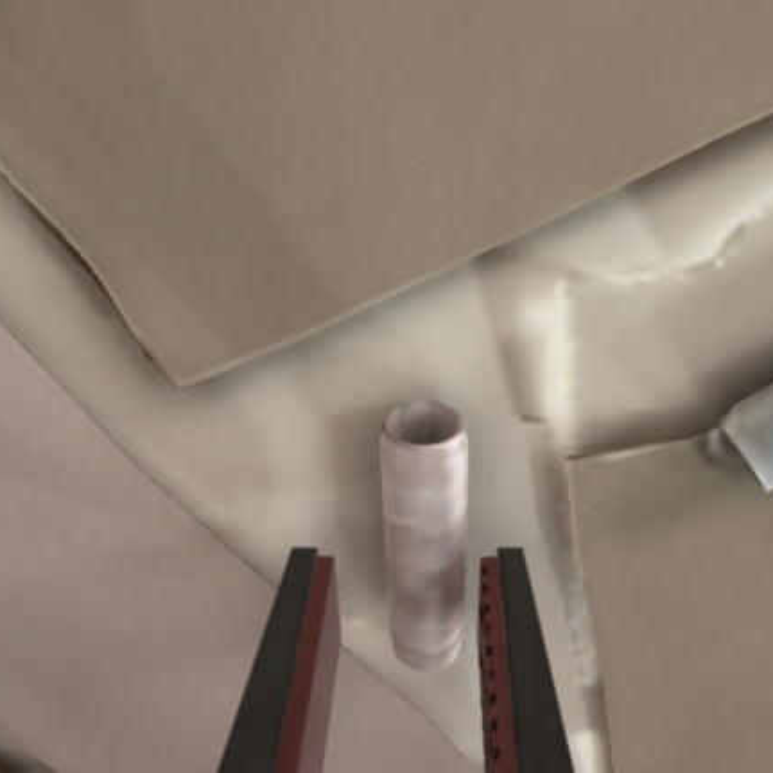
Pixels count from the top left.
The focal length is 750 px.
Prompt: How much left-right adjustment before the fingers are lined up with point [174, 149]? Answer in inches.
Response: left 1.3

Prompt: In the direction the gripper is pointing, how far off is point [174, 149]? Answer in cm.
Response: 1.3

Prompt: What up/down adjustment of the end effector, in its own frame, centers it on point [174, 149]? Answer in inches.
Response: up 3.1

